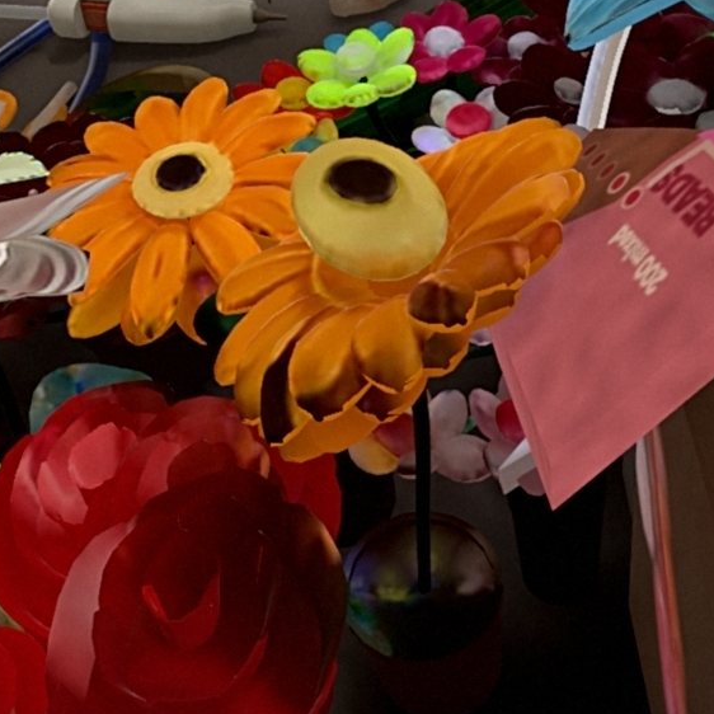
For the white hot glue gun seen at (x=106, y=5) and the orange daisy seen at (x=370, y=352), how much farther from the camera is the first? Just about 39.9 cm.
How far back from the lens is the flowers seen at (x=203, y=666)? 19.6 cm from the camera.
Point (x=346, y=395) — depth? Around 20.3 cm.
